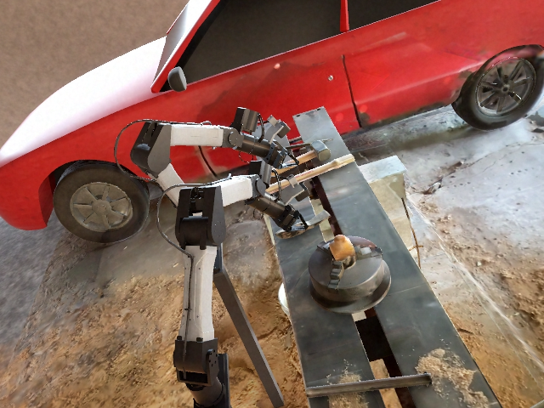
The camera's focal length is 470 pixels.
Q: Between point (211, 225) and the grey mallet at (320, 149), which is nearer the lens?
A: point (211, 225)
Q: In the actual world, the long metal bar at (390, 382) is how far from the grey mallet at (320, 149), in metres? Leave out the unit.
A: 0.95
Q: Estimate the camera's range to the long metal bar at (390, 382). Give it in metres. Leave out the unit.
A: 0.91
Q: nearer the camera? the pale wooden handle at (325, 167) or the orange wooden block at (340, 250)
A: orange wooden block
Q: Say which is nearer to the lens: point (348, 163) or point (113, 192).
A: point (348, 163)
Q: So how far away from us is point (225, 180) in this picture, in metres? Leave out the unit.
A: 1.10
